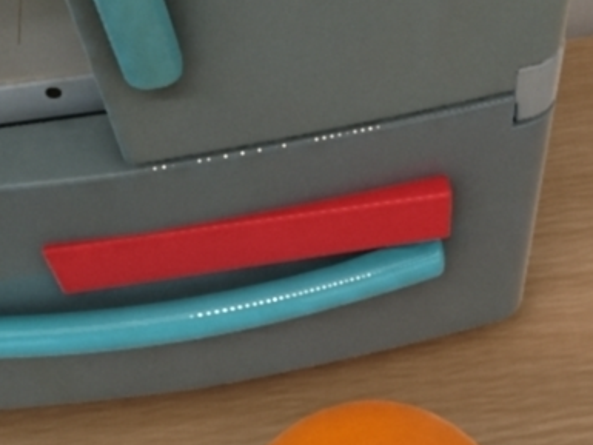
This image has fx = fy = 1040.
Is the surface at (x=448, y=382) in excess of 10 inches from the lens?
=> yes
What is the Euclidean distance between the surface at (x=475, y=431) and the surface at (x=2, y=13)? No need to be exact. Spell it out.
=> twelve inches
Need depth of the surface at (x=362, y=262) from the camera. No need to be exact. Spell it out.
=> nineteen inches
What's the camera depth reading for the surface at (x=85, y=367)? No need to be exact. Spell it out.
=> twenty-one inches
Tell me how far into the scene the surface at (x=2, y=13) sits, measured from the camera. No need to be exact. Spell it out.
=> eighteen inches
